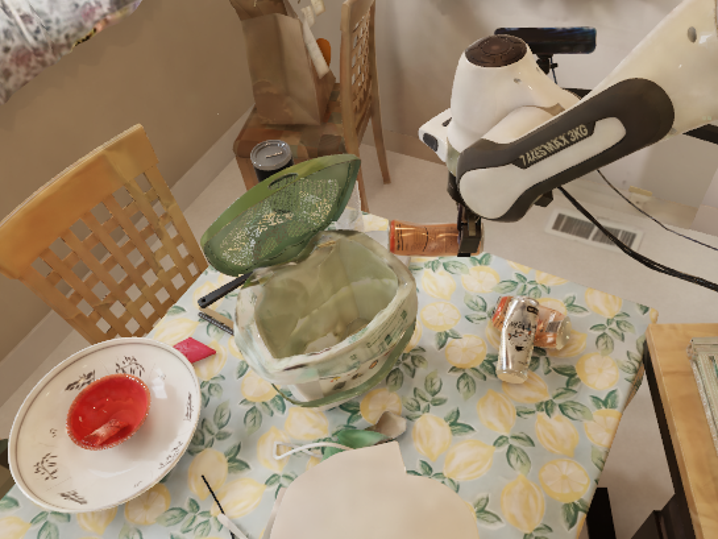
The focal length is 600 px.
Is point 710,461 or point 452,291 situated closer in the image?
point 710,461

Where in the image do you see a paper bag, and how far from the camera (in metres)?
[276, 71], 2.033 metres

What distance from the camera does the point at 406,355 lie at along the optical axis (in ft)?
3.763

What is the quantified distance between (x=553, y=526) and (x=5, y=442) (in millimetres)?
1315

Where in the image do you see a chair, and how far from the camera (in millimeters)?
(70, 190), 1318 millimeters

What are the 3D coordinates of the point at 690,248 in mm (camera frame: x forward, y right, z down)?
(2182, 1223, -77)

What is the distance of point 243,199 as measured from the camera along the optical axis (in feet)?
2.761

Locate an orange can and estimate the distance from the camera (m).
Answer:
[427, 245], 0.957 m

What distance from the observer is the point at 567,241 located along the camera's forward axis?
2.270 m

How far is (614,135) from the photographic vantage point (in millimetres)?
526

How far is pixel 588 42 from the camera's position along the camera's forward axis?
3.288ft

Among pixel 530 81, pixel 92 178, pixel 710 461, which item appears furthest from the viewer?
pixel 92 178

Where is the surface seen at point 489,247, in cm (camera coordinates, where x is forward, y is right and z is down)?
(229.8, 49.9, -8.4)

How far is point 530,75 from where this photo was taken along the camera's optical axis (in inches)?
26.57

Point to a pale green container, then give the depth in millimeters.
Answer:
(348, 274), 1100 millimeters

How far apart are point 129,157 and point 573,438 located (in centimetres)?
109.5

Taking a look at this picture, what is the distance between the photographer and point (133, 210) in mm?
1421

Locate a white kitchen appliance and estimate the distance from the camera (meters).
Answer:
[382, 513], 0.652 meters

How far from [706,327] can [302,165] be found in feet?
2.481

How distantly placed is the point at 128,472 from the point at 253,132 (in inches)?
54.49

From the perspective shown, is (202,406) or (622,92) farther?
(202,406)

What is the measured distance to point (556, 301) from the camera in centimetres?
118.8
